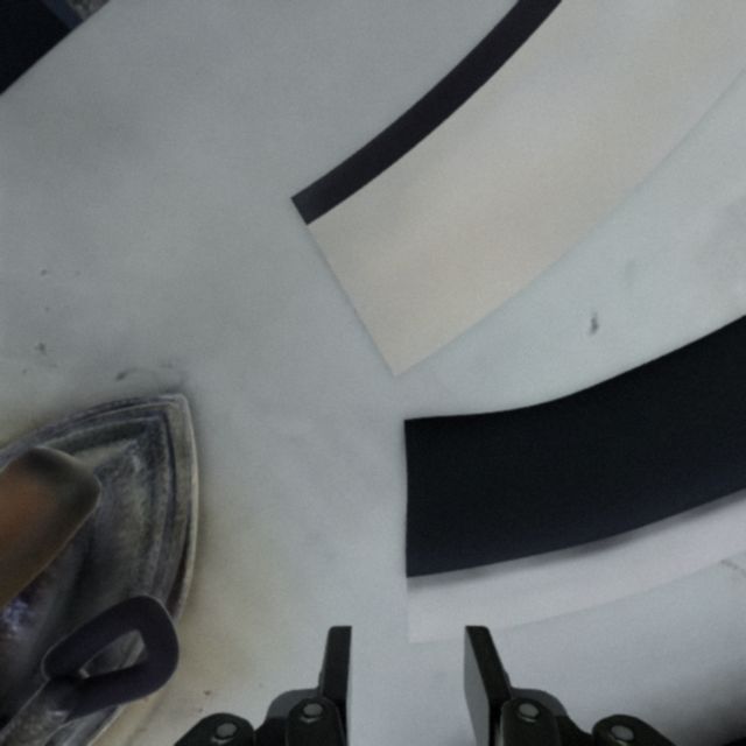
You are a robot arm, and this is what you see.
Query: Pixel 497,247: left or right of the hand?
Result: Right
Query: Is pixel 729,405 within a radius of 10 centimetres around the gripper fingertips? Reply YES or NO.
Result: NO
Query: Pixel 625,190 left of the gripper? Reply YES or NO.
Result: NO
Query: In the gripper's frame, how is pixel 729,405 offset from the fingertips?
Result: Right: 17.5 centimetres, then up: 6.6 centimetres, then forward: 11.3 centimetres
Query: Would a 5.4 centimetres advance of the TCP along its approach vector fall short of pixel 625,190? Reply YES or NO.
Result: YES
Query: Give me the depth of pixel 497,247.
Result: 27.1 centimetres
